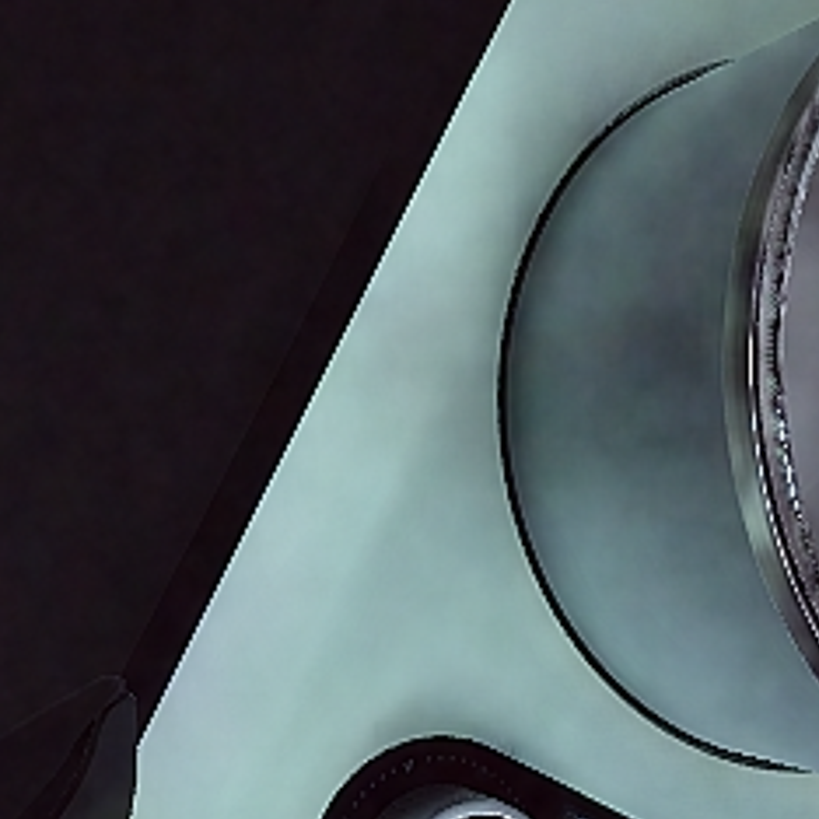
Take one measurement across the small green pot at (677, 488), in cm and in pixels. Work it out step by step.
Actual size ~ 12.9 cm
Opposite edges: (679, 727), (742, 56)
Size in the image = sqrt((742 - 679)**2 + (727 - 56)**2) = 674 px
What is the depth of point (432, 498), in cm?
32.5
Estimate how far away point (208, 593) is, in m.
0.309
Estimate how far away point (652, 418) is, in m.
0.283
